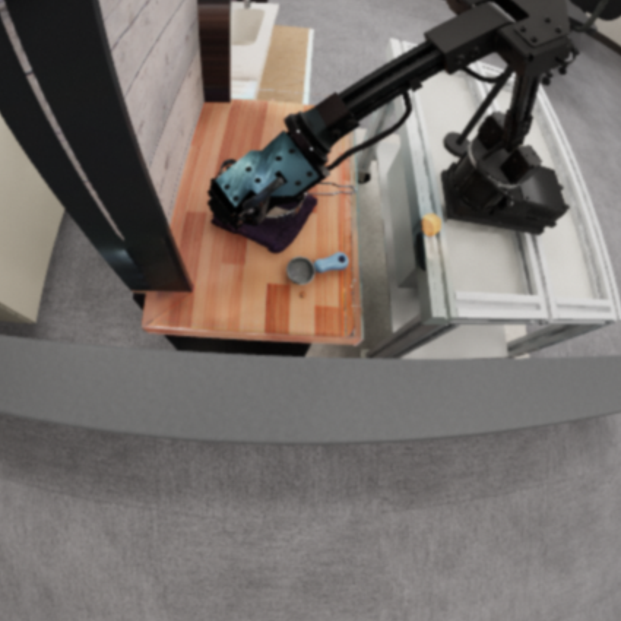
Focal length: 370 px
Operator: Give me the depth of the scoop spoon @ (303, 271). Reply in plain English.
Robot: Somewhere near 0.479 meters.
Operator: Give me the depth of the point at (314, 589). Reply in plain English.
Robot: Somewhere near 0.827 meters.
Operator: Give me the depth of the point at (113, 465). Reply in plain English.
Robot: Somewhere near 0.869 meters.
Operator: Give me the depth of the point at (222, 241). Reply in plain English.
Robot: Somewhere near 0.482 meters.
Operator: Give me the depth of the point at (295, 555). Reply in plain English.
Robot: Somewhere near 0.855 meters.
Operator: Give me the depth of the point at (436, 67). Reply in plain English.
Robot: Somewhere near 0.225 meters.
